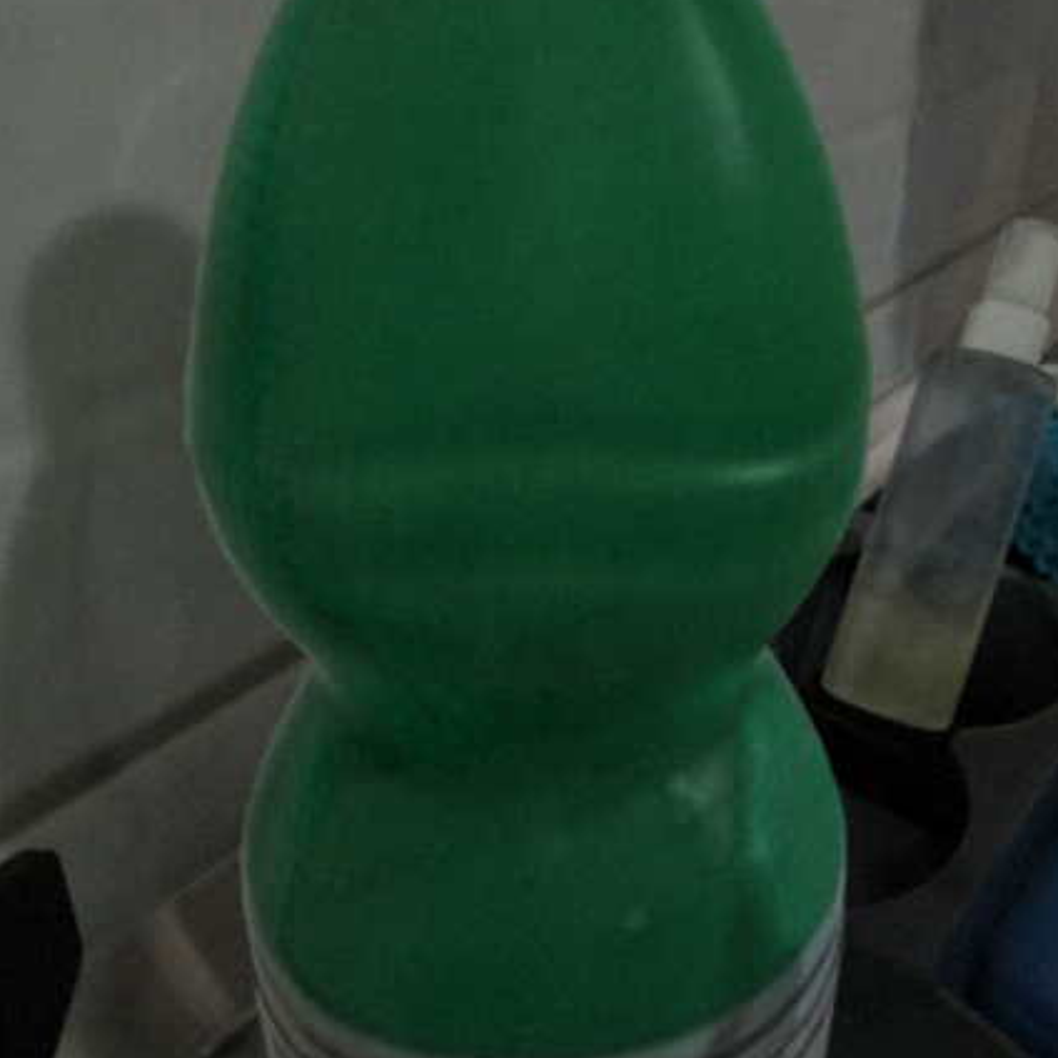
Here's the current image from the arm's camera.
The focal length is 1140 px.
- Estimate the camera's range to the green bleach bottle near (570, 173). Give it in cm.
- Looks like 9.5 centimetres.
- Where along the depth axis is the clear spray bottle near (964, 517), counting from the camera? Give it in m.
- 0.323 metres or so.
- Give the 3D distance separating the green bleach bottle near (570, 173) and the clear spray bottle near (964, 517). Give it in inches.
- Roughly 10.0 inches in a straight line.
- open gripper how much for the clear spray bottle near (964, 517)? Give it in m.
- Around 0.038 metres, I'd say.
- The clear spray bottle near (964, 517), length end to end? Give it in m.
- Looks like 0.108 metres.
